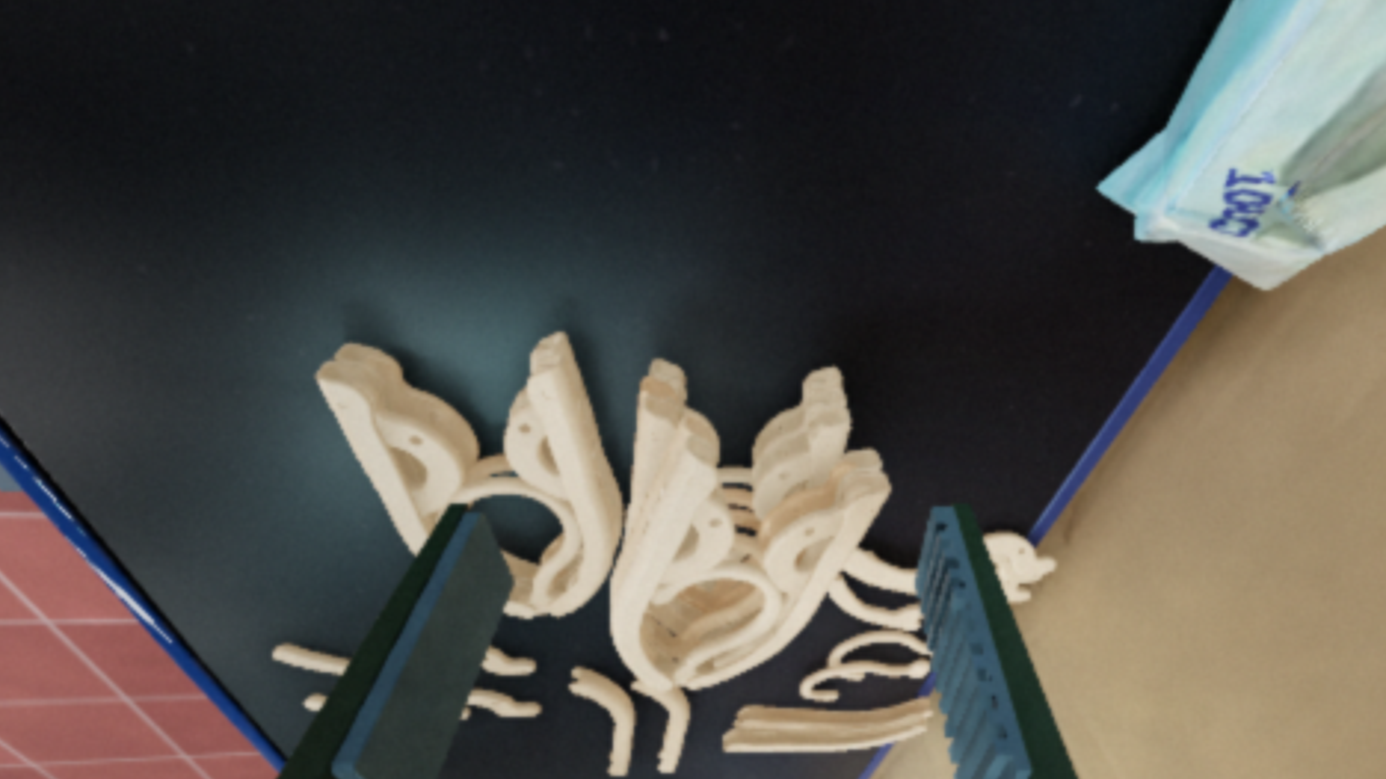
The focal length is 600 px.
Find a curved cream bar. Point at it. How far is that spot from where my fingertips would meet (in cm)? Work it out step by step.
Where the fingertips would meet: at (711, 550), depth: about 12.1 cm
Curved cream bar: at (904, 727), depth: about 39.5 cm
Forward = object depth - fingertip depth = 39.5 - 12.1 = 27.4 cm
Right of the fingertips: about 9.6 cm
Down from the fingertips: about 17.4 cm
Distance = sqrt(forward^2 + right^2 + down^2) = sqrt(27.4^2 + 9.6^2 + 17.4^2) = 33.8 cm
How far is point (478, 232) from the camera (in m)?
0.168
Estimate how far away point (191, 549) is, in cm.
23.1
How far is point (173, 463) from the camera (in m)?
0.205
